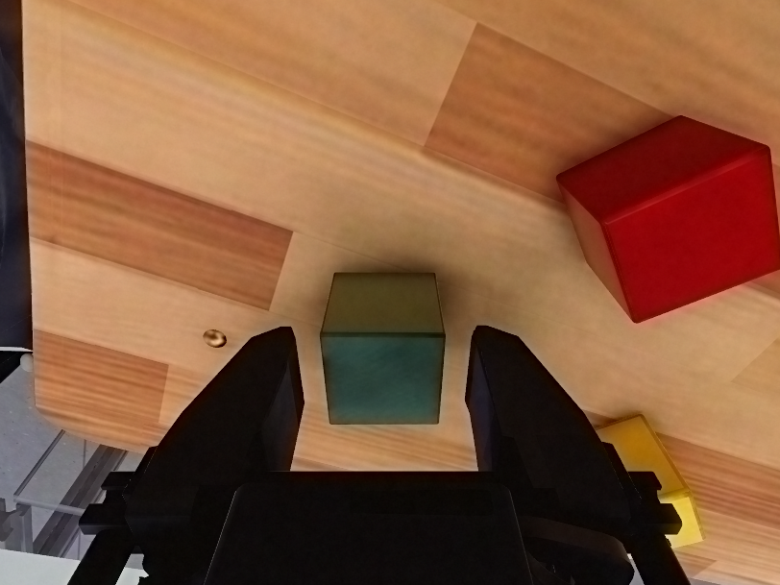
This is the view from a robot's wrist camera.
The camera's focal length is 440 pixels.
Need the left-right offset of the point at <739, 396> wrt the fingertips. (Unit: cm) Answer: Maybe 11.9 centimetres right.
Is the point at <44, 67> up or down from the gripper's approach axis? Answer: It's up.
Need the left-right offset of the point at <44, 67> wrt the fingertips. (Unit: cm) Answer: Maybe 7.4 centimetres left.
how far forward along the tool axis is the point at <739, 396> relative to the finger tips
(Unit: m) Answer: 0.019 metres along the approach axis.
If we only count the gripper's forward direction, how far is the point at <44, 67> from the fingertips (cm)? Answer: 1.6 centimetres or so.
